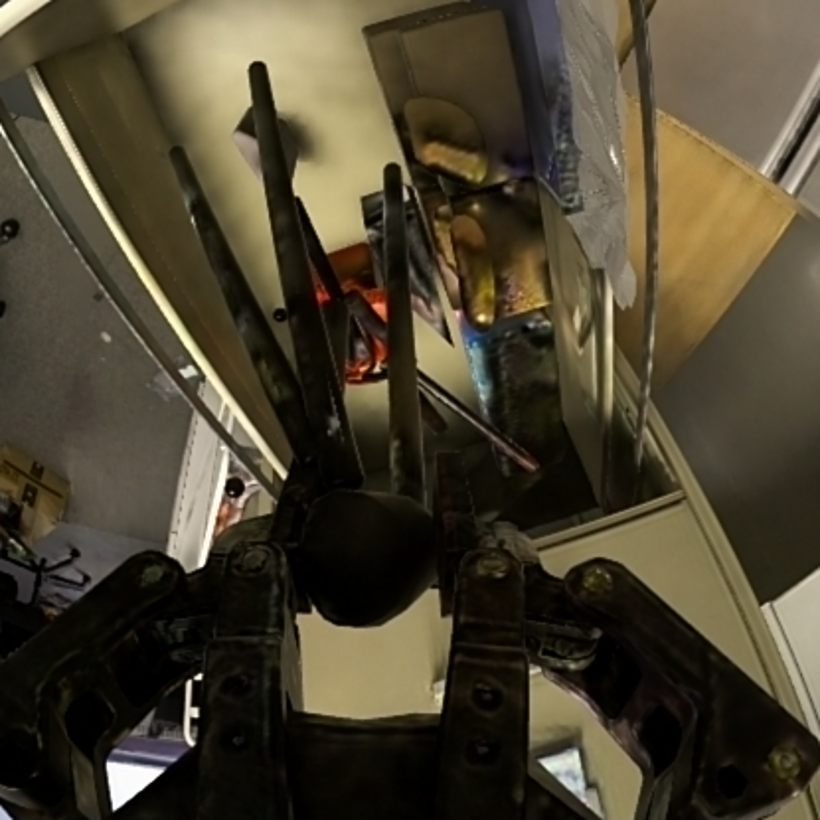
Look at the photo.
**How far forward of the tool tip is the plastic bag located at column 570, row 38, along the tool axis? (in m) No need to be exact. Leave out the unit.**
0.20

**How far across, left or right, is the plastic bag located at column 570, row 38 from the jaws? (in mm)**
105 right

